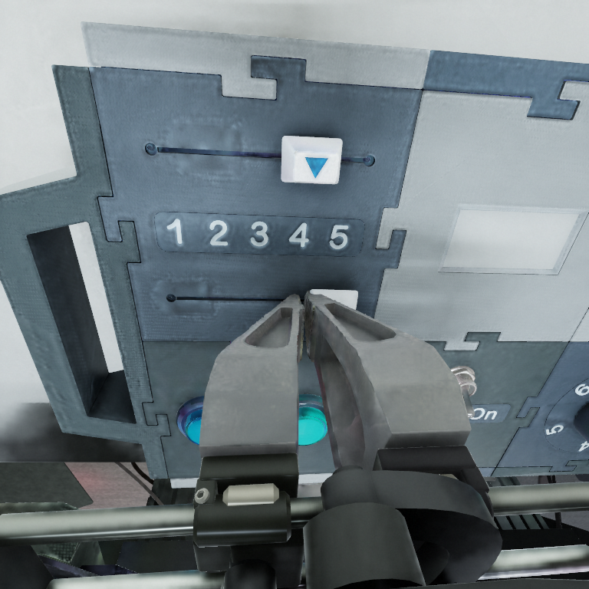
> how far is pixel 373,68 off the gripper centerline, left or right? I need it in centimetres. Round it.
2 to the right
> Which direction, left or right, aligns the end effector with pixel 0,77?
left
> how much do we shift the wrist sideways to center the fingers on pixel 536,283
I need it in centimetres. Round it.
10 to the right
